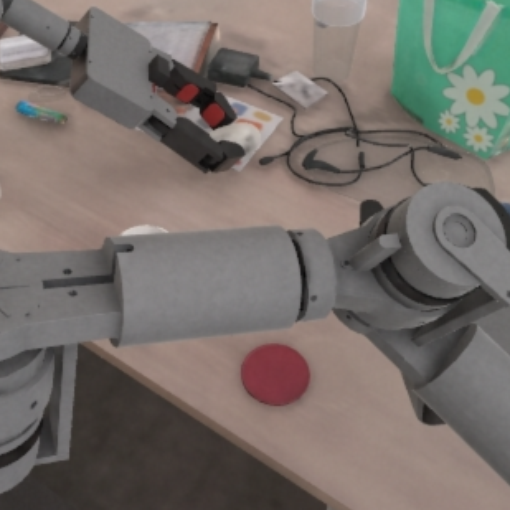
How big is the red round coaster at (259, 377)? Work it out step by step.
Actual size ≈ 8.7 cm
Edges: (241, 374), (310, 374)
Apparent size = 310 − 241 = 69 px
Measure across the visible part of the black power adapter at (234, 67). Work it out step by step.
Actual size ≈ 11.0 cm
Edges: (210, 62), (272, 76)
Apparent size = √((272 − 210)² + (76 − 62)²) = 64 px
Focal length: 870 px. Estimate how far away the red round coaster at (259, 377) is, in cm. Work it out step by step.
Distance from the camera = focal length × actual size ÷ apparent size = 870 × 8.7 ÷ 69 = 109.7 cm
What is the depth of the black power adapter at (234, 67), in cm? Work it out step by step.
Distance from the camera = focal length × actual size ÷ apparent size = 870 × 11.0 ÷ 64 = 149.5 cm
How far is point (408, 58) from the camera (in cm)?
142.8
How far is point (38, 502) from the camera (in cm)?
134.9
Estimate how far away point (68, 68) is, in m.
1.559
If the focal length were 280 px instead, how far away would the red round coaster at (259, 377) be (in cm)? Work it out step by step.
Distance from the camera = focal length × actual size ÷ apparent size = 280 × 8.7 ÷ 69 = 35.3 cm
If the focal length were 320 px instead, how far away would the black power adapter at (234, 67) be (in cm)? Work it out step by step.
Distance from the camera = focal length × actual size ÷ apparent size = 320 × 11.0 ÷ 64 = 55.0 cm
